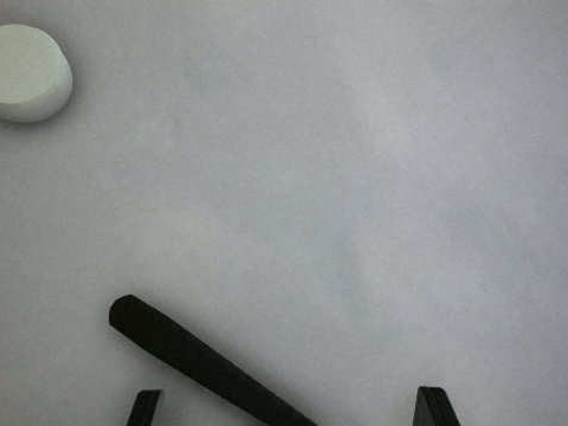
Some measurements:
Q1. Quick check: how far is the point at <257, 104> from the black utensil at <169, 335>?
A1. 84 mm

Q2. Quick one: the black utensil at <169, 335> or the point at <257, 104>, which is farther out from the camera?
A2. The point at <257, 104>

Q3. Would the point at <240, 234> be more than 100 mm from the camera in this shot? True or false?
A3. True

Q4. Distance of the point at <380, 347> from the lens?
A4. 161 mm

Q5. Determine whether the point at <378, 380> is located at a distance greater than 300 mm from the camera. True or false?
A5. False

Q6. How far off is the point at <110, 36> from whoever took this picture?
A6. 171 mm

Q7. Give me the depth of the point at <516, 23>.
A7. 201 mm

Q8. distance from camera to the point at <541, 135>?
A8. 190 mm

